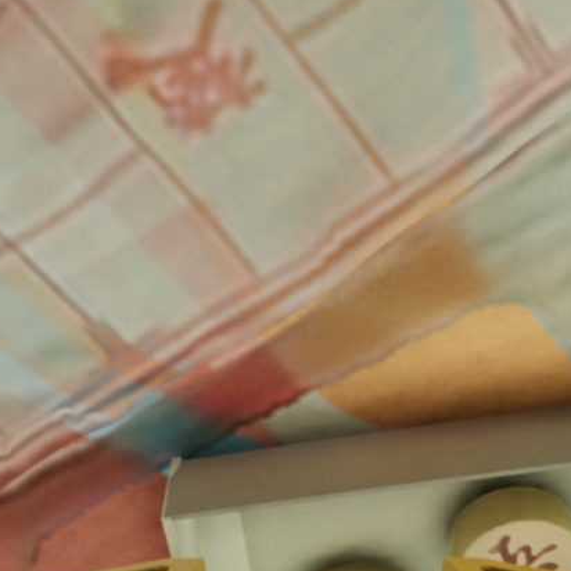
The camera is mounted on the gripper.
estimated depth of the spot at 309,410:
8.0 in
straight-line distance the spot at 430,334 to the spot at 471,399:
0.7 in
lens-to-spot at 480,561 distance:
6.0 in
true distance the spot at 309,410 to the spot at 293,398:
0.2 in
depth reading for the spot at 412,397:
8.0 in
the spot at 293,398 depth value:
7.9 in
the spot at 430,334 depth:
7.7 in
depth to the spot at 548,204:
7.1 in
